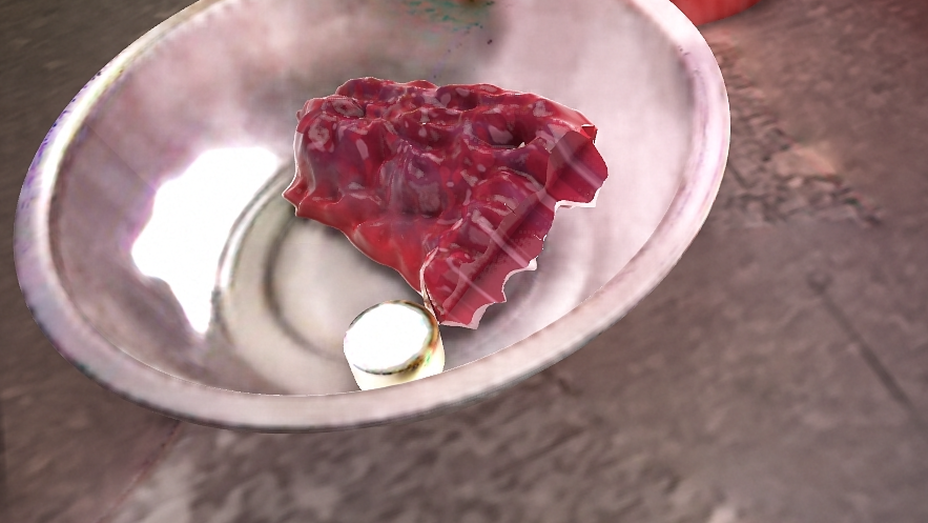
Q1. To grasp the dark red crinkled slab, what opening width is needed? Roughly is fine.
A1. 11cm

